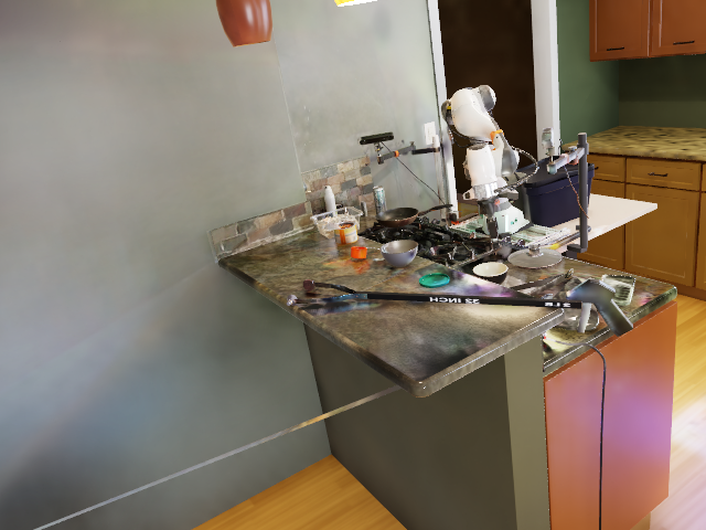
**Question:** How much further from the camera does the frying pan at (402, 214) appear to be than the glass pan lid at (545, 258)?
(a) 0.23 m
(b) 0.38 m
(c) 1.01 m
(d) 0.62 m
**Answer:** d

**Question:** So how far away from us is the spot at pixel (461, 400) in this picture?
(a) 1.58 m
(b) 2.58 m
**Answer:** a

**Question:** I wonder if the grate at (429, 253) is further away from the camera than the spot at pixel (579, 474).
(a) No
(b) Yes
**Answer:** b

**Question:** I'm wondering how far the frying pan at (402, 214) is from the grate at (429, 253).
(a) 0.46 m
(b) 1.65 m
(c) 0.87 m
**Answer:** a

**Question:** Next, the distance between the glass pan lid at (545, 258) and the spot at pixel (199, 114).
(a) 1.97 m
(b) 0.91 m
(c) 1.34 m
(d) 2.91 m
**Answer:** c

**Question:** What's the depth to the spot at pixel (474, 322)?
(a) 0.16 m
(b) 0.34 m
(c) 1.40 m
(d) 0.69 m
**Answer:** c

